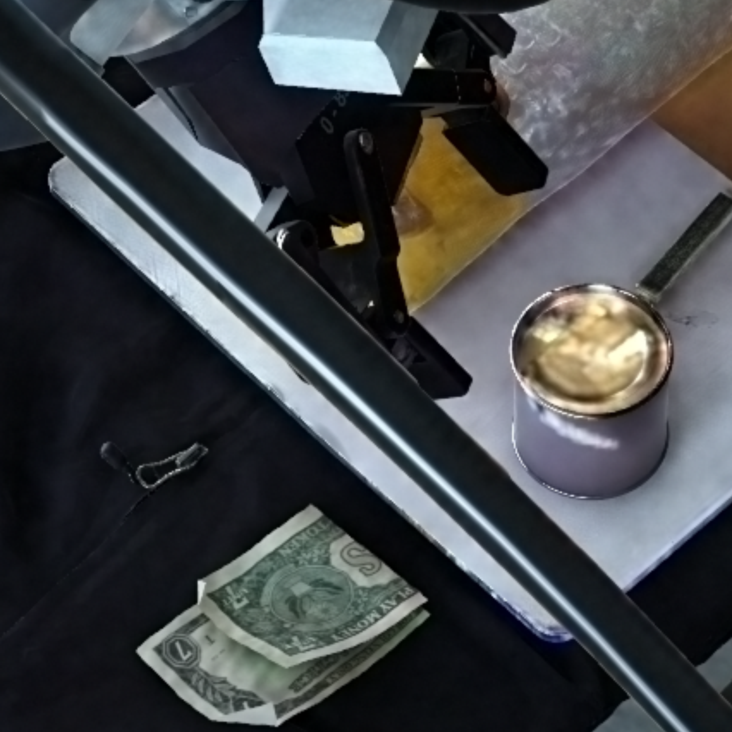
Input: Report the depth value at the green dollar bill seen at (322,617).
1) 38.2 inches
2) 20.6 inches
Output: 1)
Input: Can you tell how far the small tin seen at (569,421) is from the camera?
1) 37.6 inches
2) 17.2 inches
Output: 1)
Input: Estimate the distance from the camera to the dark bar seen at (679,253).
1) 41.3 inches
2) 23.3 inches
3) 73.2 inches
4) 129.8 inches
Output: 1)
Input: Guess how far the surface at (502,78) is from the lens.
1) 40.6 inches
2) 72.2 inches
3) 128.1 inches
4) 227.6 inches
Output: 1)
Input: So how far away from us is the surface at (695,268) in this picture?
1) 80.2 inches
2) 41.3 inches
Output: 2)
